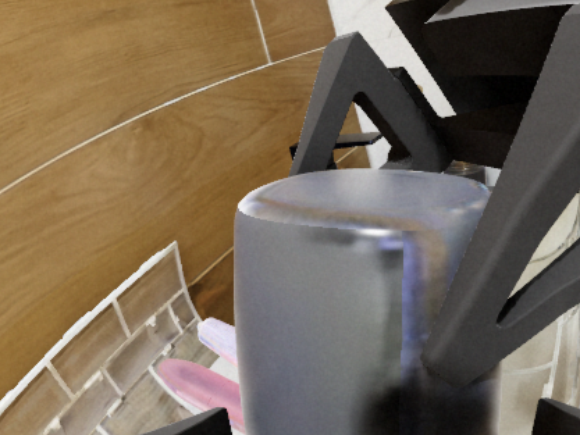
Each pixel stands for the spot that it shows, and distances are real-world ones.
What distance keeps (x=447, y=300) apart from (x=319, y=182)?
5.0 cm

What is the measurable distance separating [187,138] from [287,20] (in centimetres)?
28.4

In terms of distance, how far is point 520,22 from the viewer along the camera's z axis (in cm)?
8.0

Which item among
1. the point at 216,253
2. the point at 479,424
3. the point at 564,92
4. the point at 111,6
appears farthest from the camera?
the point at 216,253

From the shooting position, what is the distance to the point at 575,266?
7.7 centimetres

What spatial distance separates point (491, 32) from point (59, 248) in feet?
1.304

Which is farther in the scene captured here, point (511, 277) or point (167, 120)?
point (167, 120)

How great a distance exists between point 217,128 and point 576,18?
1.643ft

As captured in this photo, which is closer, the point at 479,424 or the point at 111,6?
the point at 479,424

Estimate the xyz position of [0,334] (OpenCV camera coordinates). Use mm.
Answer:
(-269, 94, 315)

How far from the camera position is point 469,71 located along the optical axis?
110 mm

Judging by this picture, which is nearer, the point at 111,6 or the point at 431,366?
the point at 431,366

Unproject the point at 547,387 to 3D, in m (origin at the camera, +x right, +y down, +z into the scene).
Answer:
(0.216, 0.146, 0.292)

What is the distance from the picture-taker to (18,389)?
0.290m

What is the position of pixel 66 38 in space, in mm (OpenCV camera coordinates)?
(-233, -180, 365)

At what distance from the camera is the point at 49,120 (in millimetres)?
360

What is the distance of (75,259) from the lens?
38.4 cm

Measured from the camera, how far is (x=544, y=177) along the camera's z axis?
0.060 m

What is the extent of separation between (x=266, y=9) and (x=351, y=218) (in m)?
0.611

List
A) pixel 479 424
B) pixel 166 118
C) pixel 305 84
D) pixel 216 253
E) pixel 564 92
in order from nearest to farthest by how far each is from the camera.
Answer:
pixel 564 92, pixel 479 424, pixel 166 118, pixel 216 253, pixel 305 84

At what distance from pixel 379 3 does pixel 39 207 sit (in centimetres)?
61.7

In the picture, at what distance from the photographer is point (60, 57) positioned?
36.3cm

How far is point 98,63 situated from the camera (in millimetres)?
398
